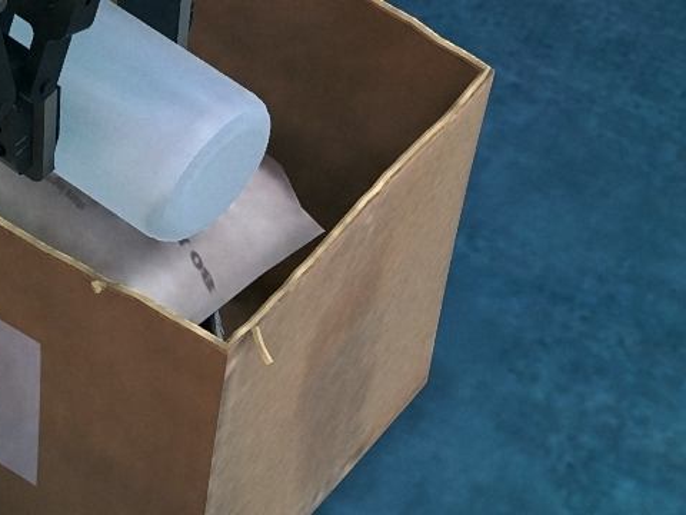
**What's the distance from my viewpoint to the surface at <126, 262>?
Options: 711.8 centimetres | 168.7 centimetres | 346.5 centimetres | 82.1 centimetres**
82.1 centimetres

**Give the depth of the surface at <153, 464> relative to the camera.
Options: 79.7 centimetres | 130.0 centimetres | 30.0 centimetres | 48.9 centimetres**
79.7 centimetres

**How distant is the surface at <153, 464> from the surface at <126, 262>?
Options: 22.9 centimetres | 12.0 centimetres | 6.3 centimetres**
6.3 centimetres

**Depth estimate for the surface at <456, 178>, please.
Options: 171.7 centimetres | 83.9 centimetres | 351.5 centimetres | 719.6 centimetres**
83.9 centimetres

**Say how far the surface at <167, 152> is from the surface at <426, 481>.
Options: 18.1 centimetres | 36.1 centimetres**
18.1 centimetres

